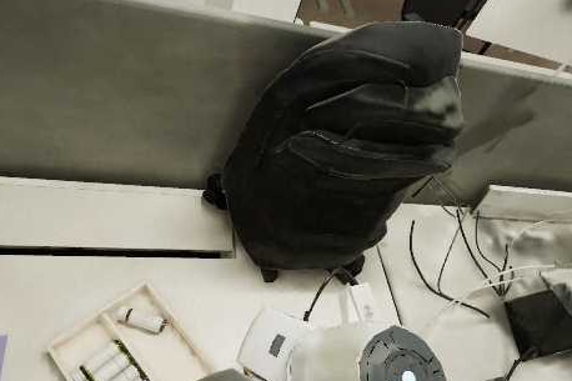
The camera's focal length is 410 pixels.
The black backpack at (324,153), length end to end? (in inches) Just the number.
20.6
Find the depth of the black backpack at (324,153). (in inches) Just the number.
23.3
